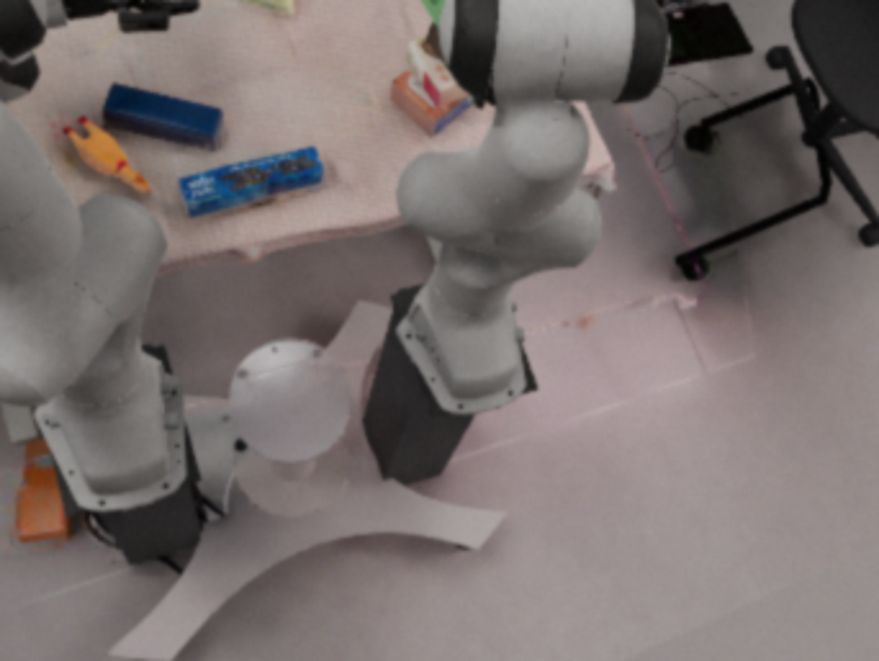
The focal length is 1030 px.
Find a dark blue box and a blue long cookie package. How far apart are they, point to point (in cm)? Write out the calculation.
Dark blue box: at (150, 119), depth ≈ 151.9 cm
Blue long cookie package: at (289, 171), depth ≈ 154.6 cm
Difference in the image plane ≈ 21.0 cm
Depth difference = 154.6 - 151.9 = 2.7 cm
Straight-line distance = sqrt(difference in the image plane^2 + depth difference^2) = sqrt(21.0^2 + 2.7^2) = 21.2 cm
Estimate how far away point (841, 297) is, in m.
2.69
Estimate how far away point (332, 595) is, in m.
2.08
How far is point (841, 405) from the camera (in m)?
2.57
